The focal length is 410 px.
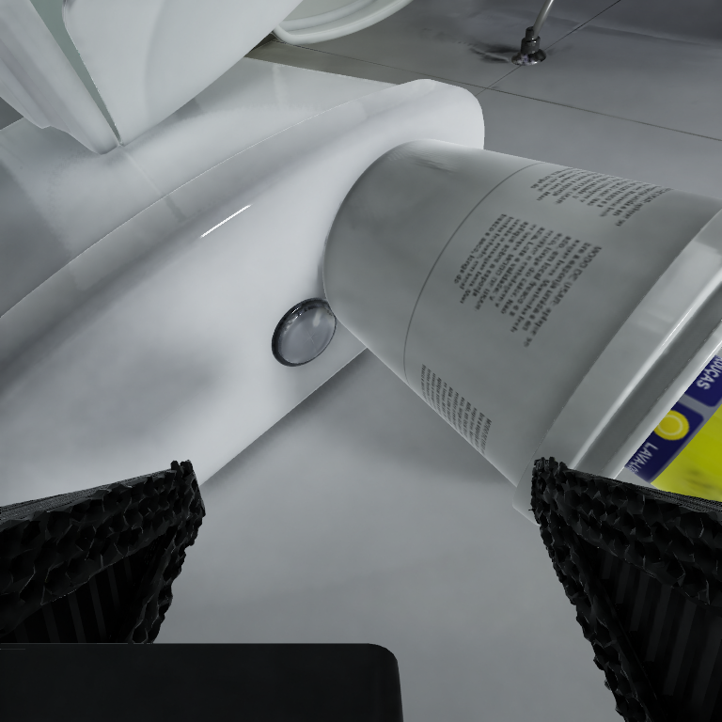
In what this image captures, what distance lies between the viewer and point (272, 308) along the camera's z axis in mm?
234

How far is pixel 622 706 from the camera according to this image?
0.078 m

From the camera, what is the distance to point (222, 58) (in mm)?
274

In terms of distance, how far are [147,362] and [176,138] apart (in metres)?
0.152

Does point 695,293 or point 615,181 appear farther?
point 615,181

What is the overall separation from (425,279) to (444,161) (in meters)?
0.066

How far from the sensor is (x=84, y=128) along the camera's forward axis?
0.234 metres

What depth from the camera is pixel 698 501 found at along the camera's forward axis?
0.069 metres

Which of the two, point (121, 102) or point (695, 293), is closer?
point (695, 293)

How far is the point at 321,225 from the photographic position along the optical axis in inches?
8.85

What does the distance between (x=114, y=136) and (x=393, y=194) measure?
0.598 ft

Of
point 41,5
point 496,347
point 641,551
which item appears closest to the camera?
point 641,551

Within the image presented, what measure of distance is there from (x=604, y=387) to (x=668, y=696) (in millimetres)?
76

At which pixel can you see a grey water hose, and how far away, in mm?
[532, 45], 574 mm

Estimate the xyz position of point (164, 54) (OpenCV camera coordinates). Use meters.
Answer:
(-0.108, -0.168, 0.228)

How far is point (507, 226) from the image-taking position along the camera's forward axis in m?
0.166

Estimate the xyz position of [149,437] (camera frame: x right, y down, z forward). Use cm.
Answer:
(-11.6, 4.2, 22.7)

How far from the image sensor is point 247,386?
0.842 feet

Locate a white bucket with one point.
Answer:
(536, 345)
